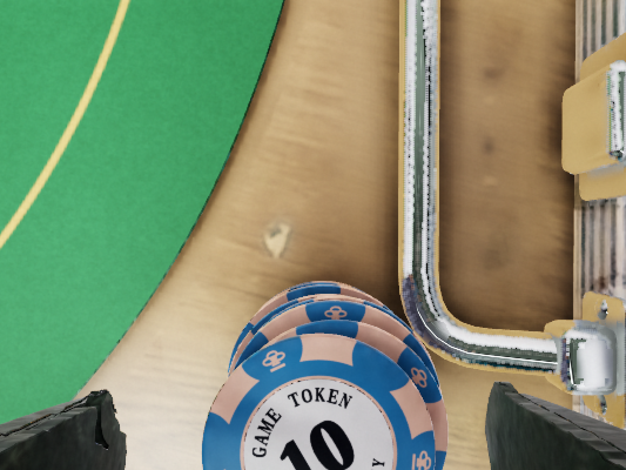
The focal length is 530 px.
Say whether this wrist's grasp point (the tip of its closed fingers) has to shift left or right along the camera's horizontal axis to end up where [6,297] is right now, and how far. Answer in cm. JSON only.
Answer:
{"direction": "left", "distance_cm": 7.2}

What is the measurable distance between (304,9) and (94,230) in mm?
73

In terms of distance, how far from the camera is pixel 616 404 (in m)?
0.104

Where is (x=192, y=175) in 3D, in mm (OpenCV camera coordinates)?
(-29, -14, 126)

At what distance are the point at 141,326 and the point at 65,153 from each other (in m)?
0.045

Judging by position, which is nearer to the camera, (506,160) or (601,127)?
(601,127)

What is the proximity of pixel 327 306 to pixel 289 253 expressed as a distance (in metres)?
0.035

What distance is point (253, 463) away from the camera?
0.294 ft

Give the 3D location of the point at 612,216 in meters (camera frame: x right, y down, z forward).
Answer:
(0.062, -0.004, 0.108)

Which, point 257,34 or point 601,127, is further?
point 257,34

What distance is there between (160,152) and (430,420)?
8.4 cm

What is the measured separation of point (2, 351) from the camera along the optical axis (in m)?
0.128

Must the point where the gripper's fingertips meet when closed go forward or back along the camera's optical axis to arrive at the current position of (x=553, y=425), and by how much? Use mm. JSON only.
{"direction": "back", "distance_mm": 23}

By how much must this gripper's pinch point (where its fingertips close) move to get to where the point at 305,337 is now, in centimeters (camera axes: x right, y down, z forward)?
(0.0, -1.2, 0.9)

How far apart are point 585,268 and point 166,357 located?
101 millimetres

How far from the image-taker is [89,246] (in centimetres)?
12.7

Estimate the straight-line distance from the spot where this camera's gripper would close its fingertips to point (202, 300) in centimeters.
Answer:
5.7

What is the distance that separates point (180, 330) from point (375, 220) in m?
0.054

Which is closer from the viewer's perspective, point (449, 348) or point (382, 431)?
point (382, 431)

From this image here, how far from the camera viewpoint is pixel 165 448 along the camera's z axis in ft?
0.427

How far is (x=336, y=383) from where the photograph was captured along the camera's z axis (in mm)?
89

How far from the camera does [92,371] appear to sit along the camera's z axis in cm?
12.8

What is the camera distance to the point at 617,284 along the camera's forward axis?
0.107m

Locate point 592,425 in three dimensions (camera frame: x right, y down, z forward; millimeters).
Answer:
(32, 22, 59)

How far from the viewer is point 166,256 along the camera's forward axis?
4.99 inches
